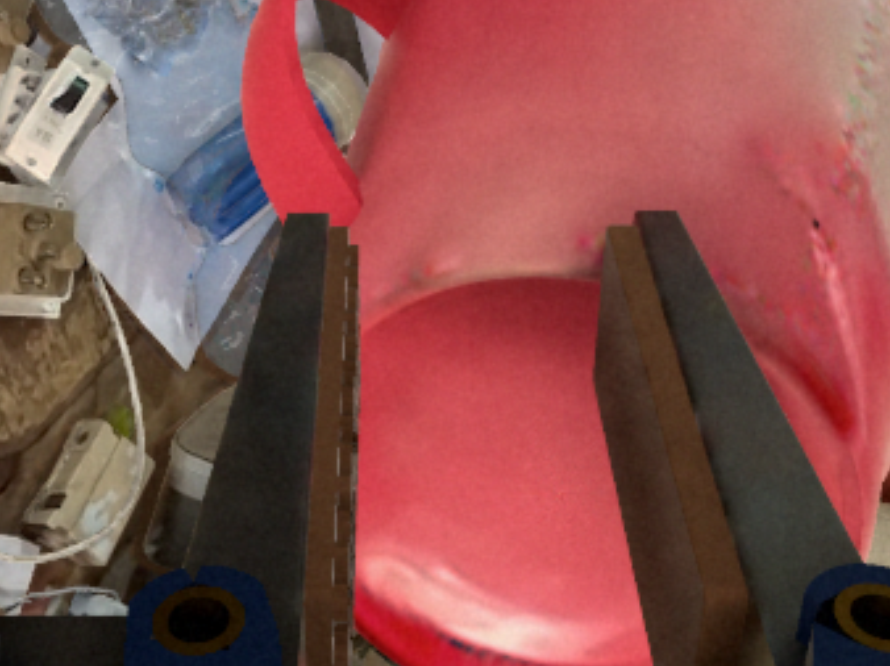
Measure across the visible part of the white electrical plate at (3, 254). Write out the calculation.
Physical size ≈ 6.5 cm
Opposite edges: (7, 315), (21, 187)
Size in pixels = √((21 − 7)² + (315 − 187)²) = 129 px
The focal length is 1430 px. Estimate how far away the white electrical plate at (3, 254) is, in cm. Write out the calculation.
Distance from the camera = focal length × physical size / size in pixels = 1430 × 6.5 / 129 = 72.1 cm
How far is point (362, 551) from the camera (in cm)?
19.6
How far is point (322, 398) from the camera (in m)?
0.120
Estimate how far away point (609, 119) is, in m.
0.166
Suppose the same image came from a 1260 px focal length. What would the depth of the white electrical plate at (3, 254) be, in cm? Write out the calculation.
Distance from the camera = focal length × physical size / size in pixels = 1260 × 6.5 / 129 = 63.5 cm
